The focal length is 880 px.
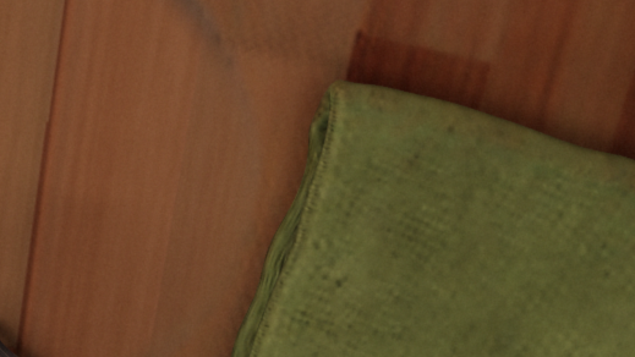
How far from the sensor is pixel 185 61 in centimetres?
19.0

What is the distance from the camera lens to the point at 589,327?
0.184m

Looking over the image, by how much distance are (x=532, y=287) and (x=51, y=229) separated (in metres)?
0.105

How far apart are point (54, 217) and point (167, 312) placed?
3.2 centimetres

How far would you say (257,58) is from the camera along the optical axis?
19.0 centimetres

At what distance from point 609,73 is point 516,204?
3.5cm

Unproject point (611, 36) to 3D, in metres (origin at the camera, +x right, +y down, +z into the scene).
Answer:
(0.062, -0.030, 0.187)

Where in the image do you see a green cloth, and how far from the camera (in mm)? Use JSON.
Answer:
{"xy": [579, 325], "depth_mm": 184}

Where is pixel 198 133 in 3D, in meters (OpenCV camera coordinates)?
(-0.025, -0.009, 0.192)

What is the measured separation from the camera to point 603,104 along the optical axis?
0.189 m

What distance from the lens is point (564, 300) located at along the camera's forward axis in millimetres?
183

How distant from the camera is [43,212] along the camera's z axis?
0.195 m

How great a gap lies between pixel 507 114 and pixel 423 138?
0.073 ft

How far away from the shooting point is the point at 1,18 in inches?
7.48

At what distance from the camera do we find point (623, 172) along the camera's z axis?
0.181 metres
